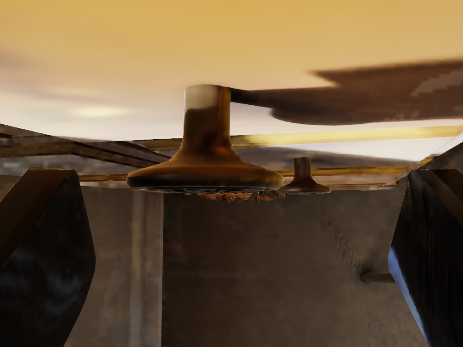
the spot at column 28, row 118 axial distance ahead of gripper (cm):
4.2
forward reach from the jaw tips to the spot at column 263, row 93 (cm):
2.2
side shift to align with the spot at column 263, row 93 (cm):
right 0.4
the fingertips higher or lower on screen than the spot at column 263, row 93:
lower
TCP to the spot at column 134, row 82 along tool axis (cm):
1.5
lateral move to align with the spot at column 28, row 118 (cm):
left 5.8
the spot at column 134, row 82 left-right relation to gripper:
left
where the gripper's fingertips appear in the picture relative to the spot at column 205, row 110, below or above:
below
